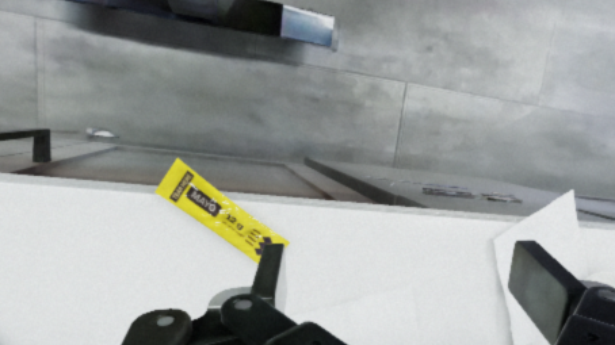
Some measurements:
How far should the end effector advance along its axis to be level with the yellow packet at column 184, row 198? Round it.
17cm.

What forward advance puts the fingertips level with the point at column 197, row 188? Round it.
17cm.

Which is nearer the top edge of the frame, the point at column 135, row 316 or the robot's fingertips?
The robot's fingertips.

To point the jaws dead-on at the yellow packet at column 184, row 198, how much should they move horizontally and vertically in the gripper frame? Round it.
14cm left, 3cm down.

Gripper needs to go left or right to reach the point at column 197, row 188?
Left.

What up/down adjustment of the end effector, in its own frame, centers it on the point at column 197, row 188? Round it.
3cm down.

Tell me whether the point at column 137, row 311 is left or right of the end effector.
Left.

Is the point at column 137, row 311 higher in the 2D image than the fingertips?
No.

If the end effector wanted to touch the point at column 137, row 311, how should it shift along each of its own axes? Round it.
18cm left, 12cm down, 15cm forward.

